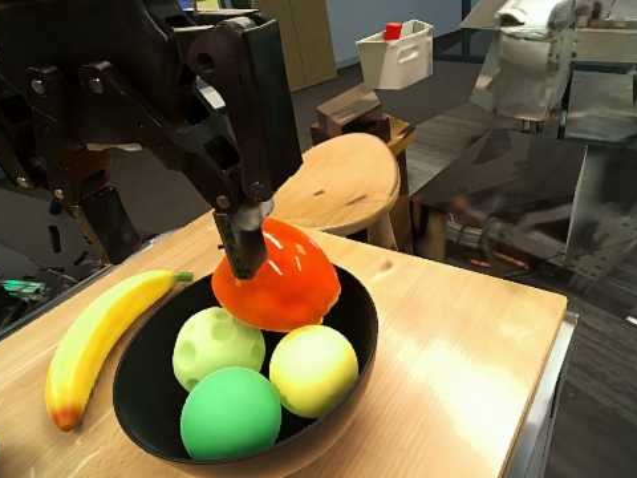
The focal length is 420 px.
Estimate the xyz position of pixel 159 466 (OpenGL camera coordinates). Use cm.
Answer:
(-10.4, -15.1, -28.4)

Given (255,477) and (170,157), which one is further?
(255,477)

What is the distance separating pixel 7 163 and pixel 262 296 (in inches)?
5.67

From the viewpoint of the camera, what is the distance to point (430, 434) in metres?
0.263

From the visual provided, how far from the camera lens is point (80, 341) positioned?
35.4 centimetres

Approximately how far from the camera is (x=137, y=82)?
150 millimetres

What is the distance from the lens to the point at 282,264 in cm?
26.8

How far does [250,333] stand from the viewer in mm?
296

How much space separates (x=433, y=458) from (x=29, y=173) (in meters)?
0.263

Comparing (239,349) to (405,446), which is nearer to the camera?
(405,446)

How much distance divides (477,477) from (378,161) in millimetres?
720

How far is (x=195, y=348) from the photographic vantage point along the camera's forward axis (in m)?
0.281

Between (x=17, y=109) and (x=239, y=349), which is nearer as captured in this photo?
(x=17, y=109)

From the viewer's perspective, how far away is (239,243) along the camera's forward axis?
180mm

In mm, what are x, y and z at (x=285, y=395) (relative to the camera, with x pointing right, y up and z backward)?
(-20, -96, -260)

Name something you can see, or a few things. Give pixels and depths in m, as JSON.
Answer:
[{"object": "yellow banana", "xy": [65, 380], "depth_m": 0.327}]

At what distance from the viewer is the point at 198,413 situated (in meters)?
0.239

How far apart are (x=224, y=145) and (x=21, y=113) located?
0.097 m
